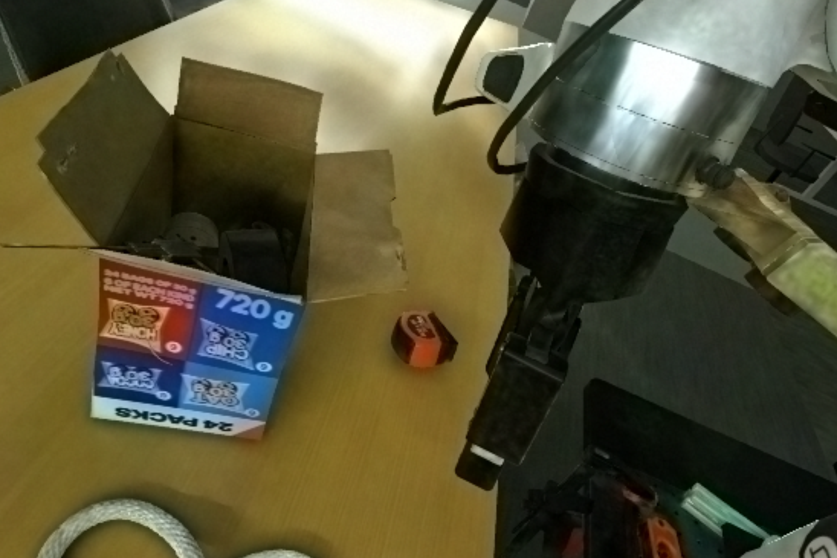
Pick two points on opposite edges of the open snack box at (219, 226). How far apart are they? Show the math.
Physical span ~ 38.4 cm
Endpoints: (192, 430), (241, 70)
Apparent span = sqrt((241 - 192)**2 + (430 - 70)**2) = 363 px
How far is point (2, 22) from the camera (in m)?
0.965
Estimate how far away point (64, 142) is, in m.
0.431
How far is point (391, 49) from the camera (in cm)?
170.7
